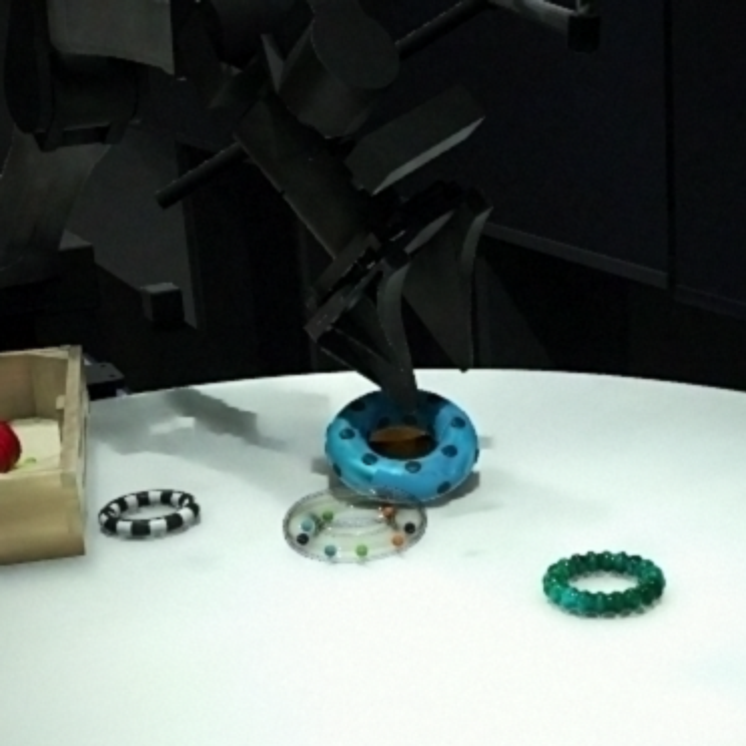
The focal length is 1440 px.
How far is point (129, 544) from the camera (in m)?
0.852
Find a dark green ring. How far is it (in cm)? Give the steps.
Position in the image: (566, 594)
Endpoints: (543, 582), (665, 582)
Size in pixels = 665 − 543 = 122 px
Actual size ≈ 6.4 cm
Distance from the camera = focal length × actual size / size in pixels = 1440 × 6.4 / 122 = 75.5 cm
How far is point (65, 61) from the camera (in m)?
1.075
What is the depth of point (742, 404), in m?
1.078
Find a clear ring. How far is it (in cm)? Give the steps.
Position in the image: (333, 538)
Endpoints: (283, 524), (427, 524)
Size in pixels = 427 − 283 = 144 px
Actual size ≈ 8.2 cm
Distance from the camera = focal length × actual size / size in pixels = 1440 × 8.2 / 144 = 82.0 cm
